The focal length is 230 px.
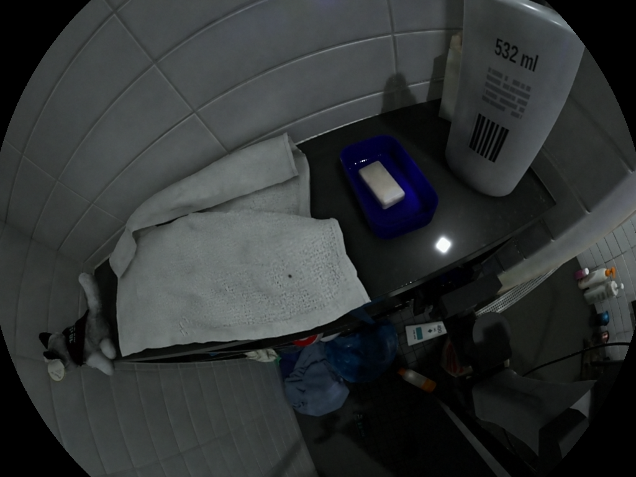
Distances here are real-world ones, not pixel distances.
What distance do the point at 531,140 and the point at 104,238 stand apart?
0.592 meters

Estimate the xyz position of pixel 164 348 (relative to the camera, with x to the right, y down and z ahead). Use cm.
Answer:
(-19.2, 13.7, 21.5)

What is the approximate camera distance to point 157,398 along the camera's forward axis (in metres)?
0.354

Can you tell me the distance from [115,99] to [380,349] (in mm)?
958

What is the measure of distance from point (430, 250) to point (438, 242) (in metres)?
0.011

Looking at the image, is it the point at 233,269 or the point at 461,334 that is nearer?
the point at 233,269

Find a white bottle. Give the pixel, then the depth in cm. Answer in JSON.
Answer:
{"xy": [500, 113], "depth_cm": 10.5}

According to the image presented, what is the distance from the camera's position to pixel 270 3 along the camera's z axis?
0.117 metres

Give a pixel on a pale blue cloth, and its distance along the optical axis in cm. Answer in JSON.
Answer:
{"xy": [314, 394], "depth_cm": 86.5}

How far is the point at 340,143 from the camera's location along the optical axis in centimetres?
25.9

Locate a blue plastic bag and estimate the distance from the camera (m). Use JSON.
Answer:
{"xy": [346, 357], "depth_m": 0.860}

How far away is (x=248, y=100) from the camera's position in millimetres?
204

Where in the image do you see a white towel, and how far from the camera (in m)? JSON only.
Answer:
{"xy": [223, 219], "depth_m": 0.212}

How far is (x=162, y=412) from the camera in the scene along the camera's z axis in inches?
13.41

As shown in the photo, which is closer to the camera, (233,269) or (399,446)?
(233,269)

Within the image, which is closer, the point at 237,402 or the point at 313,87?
the point at 313,87

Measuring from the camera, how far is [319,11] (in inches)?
5.26

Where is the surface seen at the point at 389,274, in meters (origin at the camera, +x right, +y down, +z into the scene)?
(0.061, 0.031, 0.185)

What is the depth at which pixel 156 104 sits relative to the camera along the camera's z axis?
0.164m

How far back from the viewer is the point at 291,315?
0.191 meters

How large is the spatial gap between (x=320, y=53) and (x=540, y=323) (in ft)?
4.657
